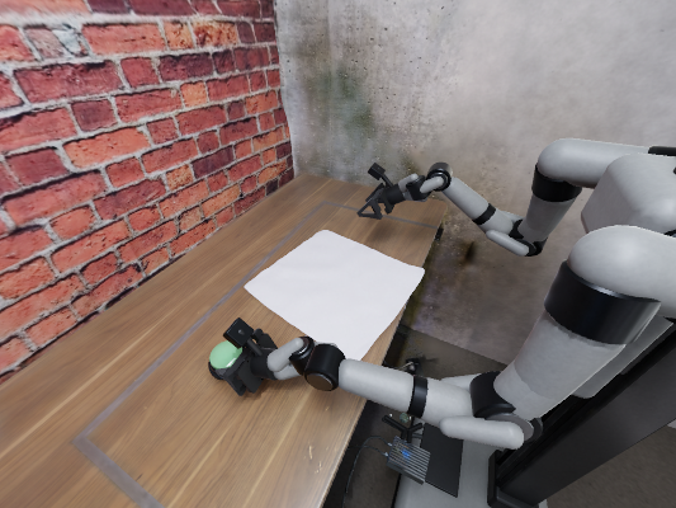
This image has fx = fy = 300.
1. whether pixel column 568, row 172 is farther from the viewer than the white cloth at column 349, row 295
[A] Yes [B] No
B
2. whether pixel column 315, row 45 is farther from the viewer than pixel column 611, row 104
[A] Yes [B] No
A
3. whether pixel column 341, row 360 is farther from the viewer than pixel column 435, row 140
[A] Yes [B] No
B
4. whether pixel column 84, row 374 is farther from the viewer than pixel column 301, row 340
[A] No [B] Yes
B
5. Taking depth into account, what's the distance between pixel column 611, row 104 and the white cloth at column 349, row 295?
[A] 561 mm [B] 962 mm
B
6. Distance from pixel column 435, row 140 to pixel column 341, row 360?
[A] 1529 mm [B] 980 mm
B
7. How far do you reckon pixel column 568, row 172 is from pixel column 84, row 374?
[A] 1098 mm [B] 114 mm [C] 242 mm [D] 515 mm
A
